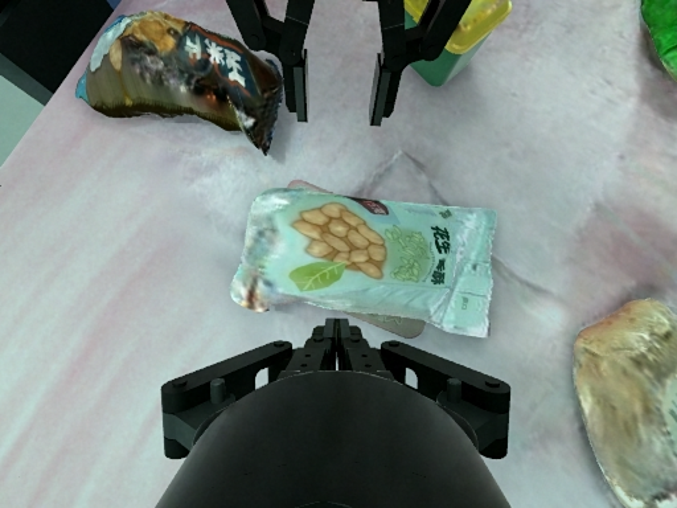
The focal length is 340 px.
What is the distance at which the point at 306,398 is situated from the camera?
0.064m

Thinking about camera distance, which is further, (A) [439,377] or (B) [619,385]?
(B) [619,385]

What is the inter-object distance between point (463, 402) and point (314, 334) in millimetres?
89

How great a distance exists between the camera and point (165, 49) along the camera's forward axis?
29.8cm

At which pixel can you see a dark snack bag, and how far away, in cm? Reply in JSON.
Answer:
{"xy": [177, 68], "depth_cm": 30.1}

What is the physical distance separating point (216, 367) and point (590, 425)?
33.0cm

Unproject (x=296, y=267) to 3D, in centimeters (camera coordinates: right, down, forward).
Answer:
(-3.4, 1.1, 27.8)

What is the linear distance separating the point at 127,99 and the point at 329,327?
11.80 inches

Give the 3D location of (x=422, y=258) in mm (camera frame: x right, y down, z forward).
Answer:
(68, 4, 276)

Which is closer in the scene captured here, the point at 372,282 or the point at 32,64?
the point at 372,282

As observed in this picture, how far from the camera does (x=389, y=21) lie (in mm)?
167

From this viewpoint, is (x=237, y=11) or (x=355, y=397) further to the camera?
(x=237, y=11)

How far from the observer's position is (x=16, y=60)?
0.381m

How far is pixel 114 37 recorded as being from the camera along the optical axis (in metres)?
0.304

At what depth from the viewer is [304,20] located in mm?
167

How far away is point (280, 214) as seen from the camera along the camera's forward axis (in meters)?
0.286

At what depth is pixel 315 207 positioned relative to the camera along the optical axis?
0.282 meters
